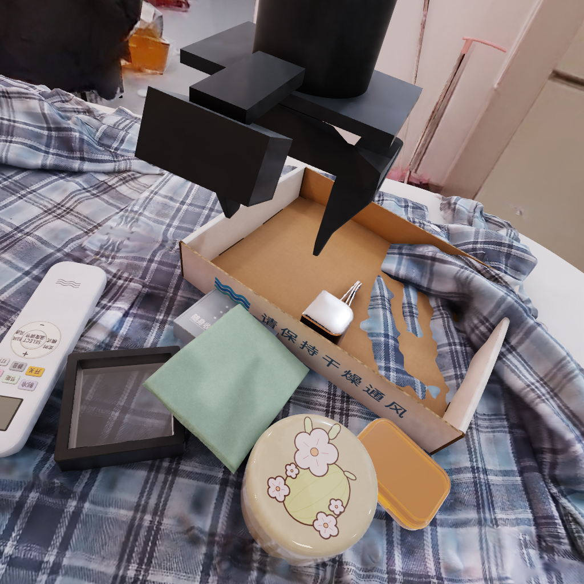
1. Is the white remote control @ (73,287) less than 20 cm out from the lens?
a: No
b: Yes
a
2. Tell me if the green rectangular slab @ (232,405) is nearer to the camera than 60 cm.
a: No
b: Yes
b
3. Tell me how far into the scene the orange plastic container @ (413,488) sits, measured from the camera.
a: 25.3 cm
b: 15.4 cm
a
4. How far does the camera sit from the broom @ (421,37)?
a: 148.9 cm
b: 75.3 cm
a
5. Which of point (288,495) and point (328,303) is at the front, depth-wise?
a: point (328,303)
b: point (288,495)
b
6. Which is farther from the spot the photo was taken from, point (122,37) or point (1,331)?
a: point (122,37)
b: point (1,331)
a
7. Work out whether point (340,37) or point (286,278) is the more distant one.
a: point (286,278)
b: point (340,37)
a
